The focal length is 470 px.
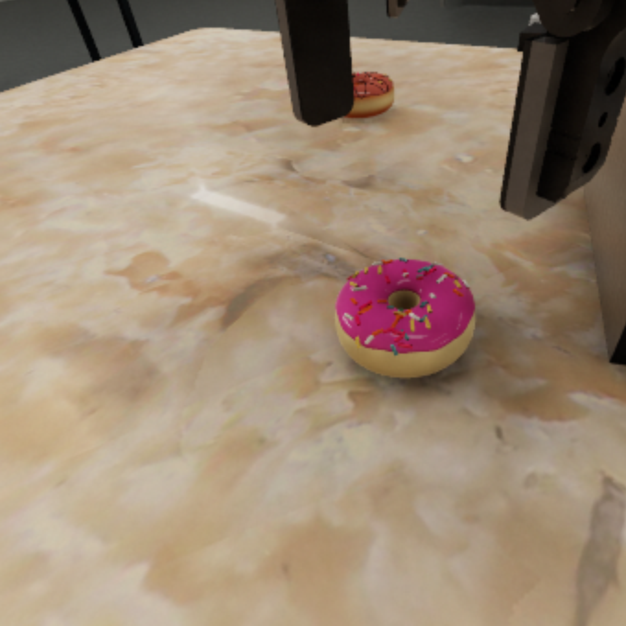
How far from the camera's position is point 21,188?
0.354 meters

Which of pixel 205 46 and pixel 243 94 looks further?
pixel 205 46

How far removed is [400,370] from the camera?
6.51 inches

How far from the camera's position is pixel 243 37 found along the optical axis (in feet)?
2.148

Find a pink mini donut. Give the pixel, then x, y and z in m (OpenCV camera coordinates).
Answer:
(429, 330), at (0.042, 0.006, 0.160)

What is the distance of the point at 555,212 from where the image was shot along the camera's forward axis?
0.800 feet

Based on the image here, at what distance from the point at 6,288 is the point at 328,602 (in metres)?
0.229

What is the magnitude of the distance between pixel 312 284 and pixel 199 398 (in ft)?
0.251

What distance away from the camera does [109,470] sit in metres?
0.164

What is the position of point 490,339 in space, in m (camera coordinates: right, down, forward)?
(0.072, 0.011, 0.182)

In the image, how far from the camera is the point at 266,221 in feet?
0.906

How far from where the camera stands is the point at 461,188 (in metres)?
0.276

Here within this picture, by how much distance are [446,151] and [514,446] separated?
0.760 feet

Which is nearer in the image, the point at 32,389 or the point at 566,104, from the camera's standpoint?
the point at 566,104

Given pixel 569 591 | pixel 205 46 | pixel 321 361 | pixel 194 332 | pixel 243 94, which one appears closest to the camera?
pixel 569 591

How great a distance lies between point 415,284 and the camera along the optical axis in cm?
18.1

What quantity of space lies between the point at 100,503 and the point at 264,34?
67.1cm

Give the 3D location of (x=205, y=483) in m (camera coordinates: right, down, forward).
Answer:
(-0.034, 0.055, 0.155)
